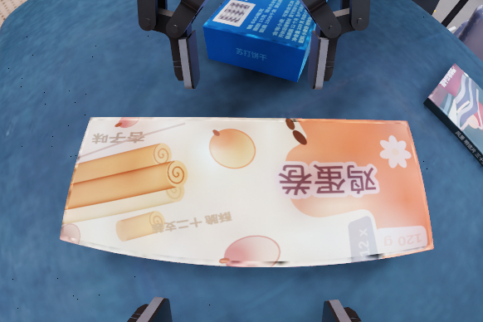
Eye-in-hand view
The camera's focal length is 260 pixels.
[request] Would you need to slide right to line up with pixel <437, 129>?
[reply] yes
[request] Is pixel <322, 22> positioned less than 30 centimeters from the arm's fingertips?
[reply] yes
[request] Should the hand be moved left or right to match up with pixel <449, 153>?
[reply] right
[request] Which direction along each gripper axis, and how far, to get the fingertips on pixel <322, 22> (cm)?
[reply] 4.5 centimeters right, 16.4 centimeters up, 1.4 centimeters forward
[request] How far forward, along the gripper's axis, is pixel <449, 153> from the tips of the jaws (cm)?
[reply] 8.8 centimeters
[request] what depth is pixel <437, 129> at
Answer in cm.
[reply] 22.3 centimeters
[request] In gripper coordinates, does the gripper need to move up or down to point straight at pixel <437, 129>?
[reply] up
